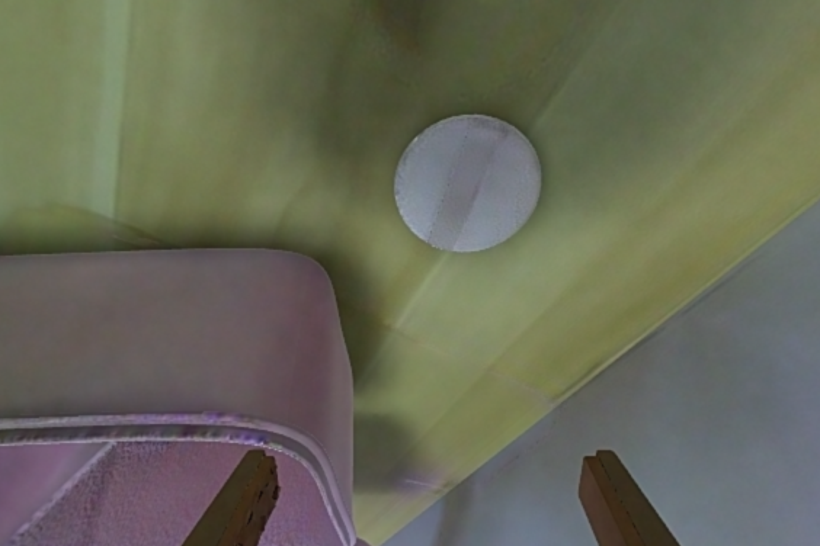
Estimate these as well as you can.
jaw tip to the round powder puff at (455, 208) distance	10.3 centimeters.
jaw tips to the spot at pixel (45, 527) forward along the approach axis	7.4 centimeters.
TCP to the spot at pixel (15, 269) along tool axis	9.1 centimeters.
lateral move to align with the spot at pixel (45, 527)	Left by 18.6 centimeters.
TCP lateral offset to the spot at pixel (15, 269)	Left by 17.3 centimeters.
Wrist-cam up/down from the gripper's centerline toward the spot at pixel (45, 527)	Down.
